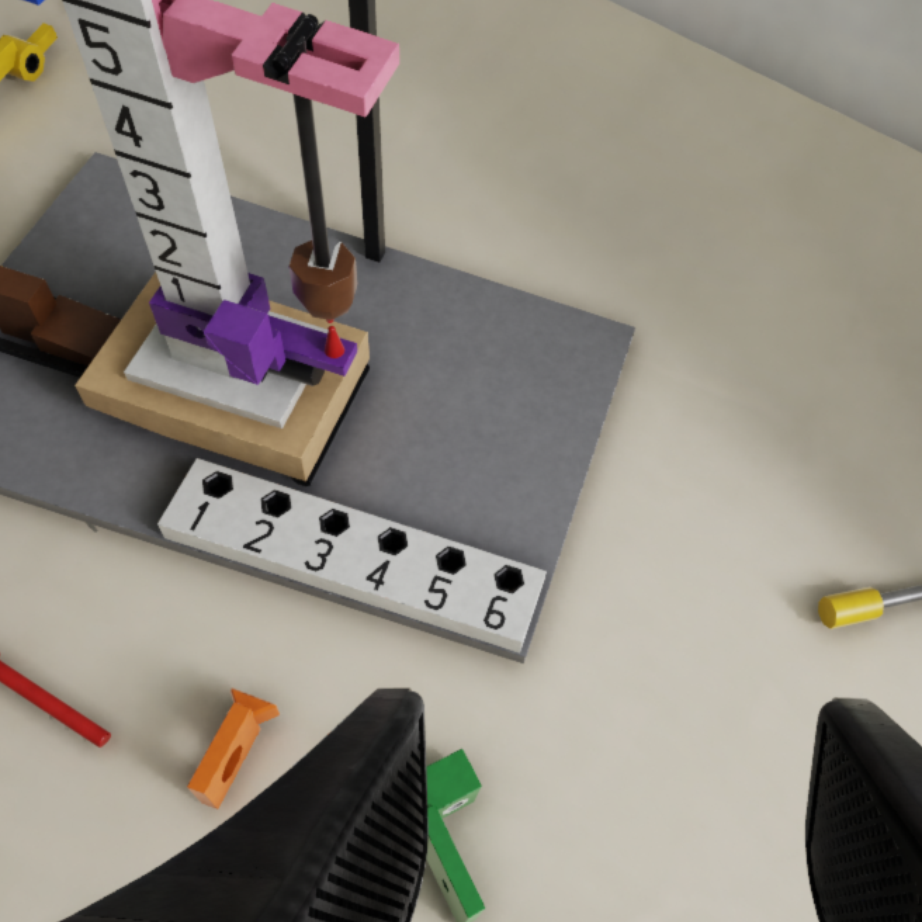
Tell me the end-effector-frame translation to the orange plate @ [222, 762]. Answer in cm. You'd move 14.2 centimetres to the left, 14.3 centimetres down and 19.8 centimetres forward.
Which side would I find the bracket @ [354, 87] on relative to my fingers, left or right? left
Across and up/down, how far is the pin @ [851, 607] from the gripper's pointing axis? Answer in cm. Aligning the claw with the pin @ [851, 607] in the gripper frame takes 10.9 centimetres to the right and 13.0 centimetres down.
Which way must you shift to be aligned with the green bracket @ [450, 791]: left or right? That's left.
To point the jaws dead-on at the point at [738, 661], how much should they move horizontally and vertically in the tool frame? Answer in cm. To center the point at [738, 661] on the tool axis, the gripper moves 5.7 centimetres to the right and 15.1 centimetres down.
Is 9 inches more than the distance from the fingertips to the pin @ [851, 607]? No.
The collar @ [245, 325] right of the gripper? No.
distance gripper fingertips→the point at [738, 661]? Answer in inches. Roughly 12.9 inches.
